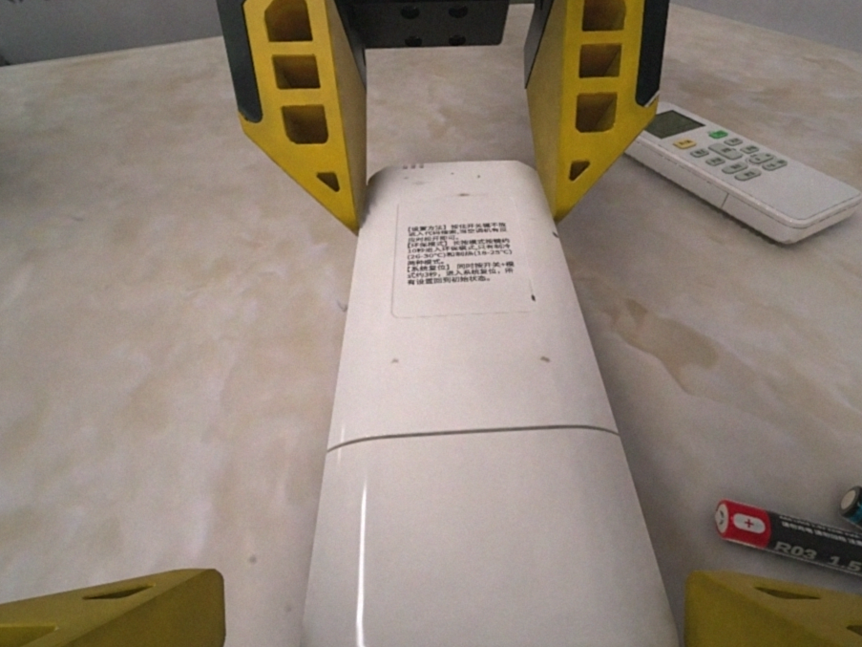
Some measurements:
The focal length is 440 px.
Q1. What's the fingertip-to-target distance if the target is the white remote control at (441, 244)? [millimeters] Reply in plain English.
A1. 74 mm.

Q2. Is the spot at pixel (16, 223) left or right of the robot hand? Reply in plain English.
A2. I'd say left.

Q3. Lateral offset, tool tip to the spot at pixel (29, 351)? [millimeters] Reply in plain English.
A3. Roughly 163 mm left for the spot at pixel (29, 351).

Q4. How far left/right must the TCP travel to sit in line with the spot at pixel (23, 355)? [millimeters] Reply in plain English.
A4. From here, 164 mm left.

